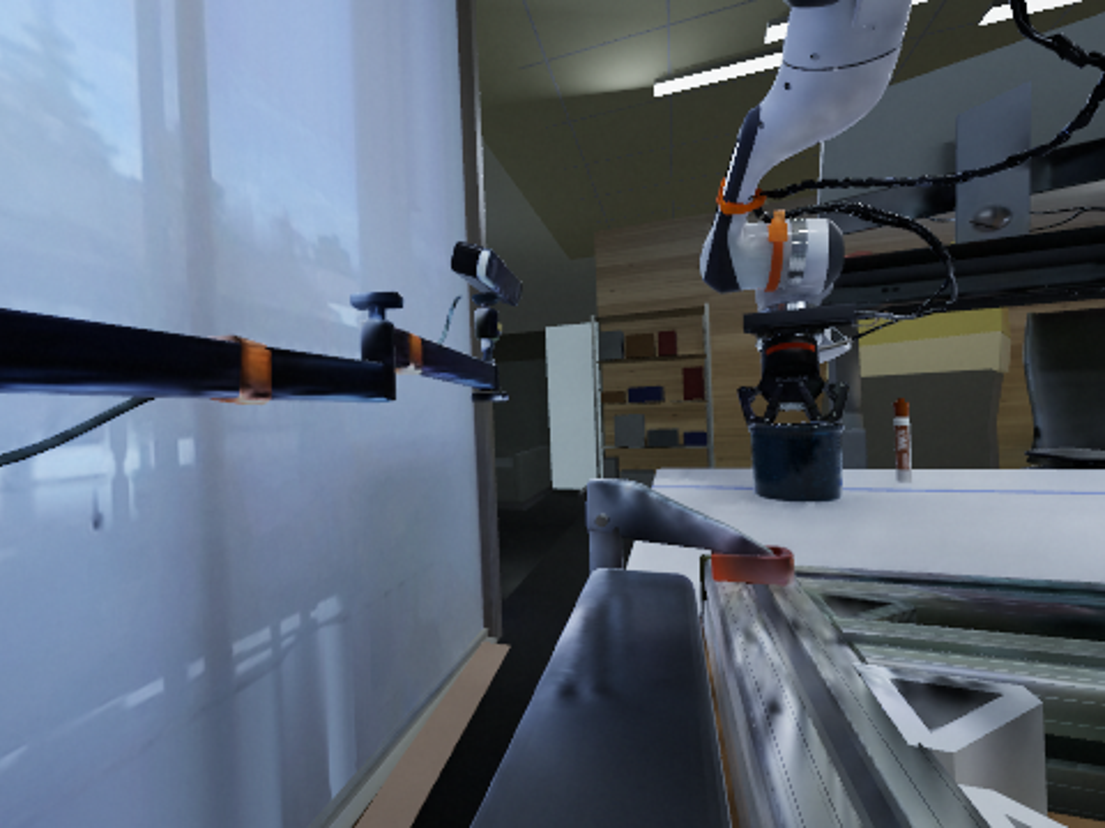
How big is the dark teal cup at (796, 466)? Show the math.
Actual size ~ 9.3 cm
Opposite edges: (796, 423), (796, 500)
Size in pixels = 500 - 423 = 77 px
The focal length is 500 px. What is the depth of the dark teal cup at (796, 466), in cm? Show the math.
Depth = focal length * actual size / size in pixels = 500 * 9.3 / 77 = 60.4 cm
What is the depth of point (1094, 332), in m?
1.491
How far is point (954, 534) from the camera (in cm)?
43.9
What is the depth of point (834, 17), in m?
0.496
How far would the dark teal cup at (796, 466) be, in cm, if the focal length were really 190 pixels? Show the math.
Depth = focal length * actual size / size in pixels = 190 * 9.3 / 77 = 22.9 cm
